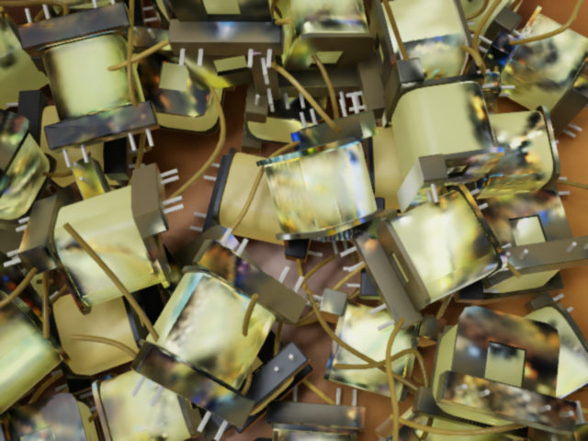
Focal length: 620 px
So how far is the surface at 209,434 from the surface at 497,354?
5.0 centimetres
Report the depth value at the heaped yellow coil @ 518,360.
8.6 centimetres
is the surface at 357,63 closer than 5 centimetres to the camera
no
